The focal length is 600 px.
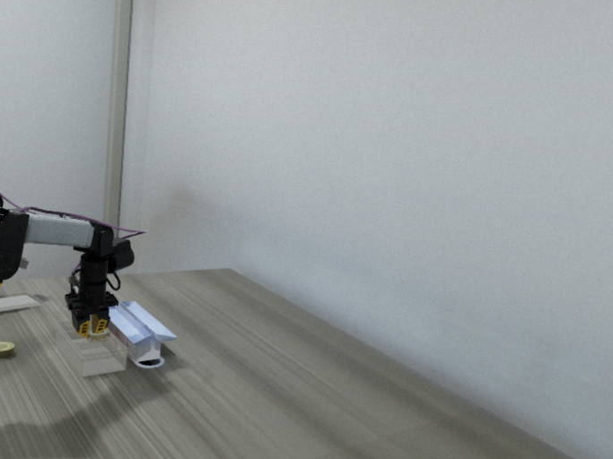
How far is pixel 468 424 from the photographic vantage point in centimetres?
127.8

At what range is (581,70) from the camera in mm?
1208

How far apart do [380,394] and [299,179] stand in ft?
2.779

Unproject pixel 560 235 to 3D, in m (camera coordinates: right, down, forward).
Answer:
(0.534, 0.013, 1.245)

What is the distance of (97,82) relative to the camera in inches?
119.33

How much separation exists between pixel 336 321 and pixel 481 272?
1.873 ft

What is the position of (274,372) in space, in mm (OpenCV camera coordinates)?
(-77, 343, 1422)

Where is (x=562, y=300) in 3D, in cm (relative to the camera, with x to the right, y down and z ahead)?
(53.7, 15.1, 124.3)

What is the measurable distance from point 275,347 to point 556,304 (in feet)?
2.331

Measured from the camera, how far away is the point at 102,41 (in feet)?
9.856

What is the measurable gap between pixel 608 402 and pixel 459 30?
2.971 ft

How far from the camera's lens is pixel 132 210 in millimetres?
3060

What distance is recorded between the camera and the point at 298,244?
6.543 ft

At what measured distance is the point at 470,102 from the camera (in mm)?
1427

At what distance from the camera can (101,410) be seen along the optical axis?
45.60 inches

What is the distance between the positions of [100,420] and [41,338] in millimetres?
434

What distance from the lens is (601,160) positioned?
117.5cm
